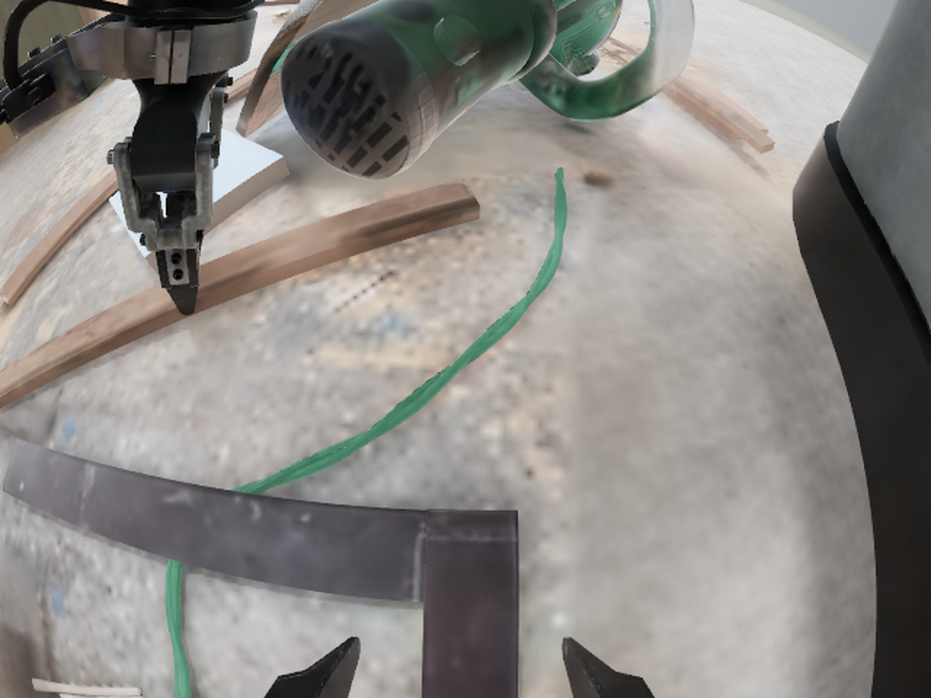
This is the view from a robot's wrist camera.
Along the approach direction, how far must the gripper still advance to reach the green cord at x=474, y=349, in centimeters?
7.7 cm.
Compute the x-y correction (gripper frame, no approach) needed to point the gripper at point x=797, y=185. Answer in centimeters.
Right 18.4 cm / up 18.4 cm.
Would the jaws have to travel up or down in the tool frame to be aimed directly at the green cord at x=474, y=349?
Up.
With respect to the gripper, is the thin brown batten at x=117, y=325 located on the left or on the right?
Left.
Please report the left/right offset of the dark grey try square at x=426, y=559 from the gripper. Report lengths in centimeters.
Left 1.3 cm.
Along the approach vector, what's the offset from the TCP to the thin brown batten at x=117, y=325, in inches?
3.0 in.
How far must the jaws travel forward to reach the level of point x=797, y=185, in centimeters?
4.8 cm.
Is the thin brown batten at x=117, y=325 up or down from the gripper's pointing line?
Up.
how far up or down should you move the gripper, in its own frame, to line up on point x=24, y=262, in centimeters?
Up 17.7 cm.
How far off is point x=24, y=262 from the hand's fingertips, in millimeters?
447 mm.
